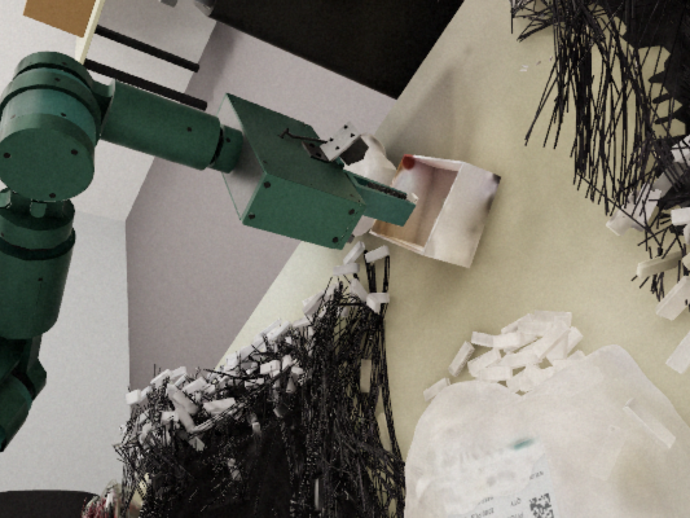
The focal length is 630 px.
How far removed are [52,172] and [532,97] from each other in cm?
39.8

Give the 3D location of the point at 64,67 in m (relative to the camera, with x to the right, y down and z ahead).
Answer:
(-0.183, -0.124, 0.412)

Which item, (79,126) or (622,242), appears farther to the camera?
(622,242)

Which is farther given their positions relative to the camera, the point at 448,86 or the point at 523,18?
the point at 448,86

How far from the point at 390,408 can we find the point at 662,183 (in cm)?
33.5

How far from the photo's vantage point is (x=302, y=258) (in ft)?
2.796

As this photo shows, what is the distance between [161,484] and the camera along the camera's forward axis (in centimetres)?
76.4

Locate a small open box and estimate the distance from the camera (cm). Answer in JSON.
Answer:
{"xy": [456, 232], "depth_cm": 56.1}

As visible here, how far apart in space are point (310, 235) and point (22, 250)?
20.5 cm

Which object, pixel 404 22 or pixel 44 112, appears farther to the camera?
pixel 404 22

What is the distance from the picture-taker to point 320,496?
2.187ft

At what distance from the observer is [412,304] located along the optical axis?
2.093 feet

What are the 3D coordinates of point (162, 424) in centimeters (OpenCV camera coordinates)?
(-21.9, 19.8, 75.8)

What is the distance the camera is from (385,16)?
713 mm

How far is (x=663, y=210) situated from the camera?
433 millimetres

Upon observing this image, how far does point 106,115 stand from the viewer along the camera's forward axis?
0.436 metres

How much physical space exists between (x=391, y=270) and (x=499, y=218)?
0.506 feet

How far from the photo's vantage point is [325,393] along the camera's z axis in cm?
62.8
